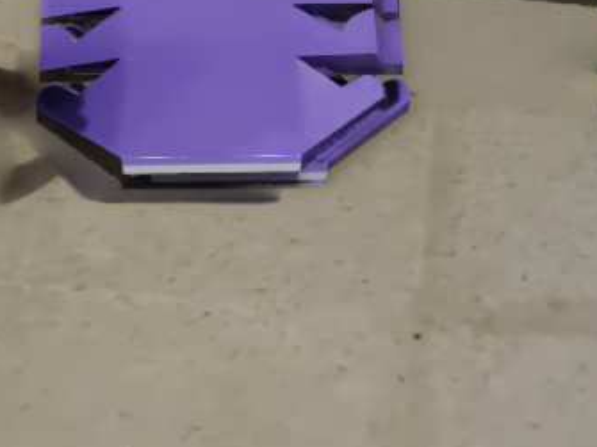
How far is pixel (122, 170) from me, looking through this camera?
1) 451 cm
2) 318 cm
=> 2
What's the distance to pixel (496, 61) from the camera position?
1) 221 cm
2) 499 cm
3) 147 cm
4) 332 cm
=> 4
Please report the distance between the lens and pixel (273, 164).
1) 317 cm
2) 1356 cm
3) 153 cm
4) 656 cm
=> 1
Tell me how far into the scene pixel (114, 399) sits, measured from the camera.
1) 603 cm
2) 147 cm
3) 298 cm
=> 3
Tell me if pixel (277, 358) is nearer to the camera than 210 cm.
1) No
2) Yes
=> 1
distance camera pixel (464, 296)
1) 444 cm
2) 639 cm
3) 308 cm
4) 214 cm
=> 3
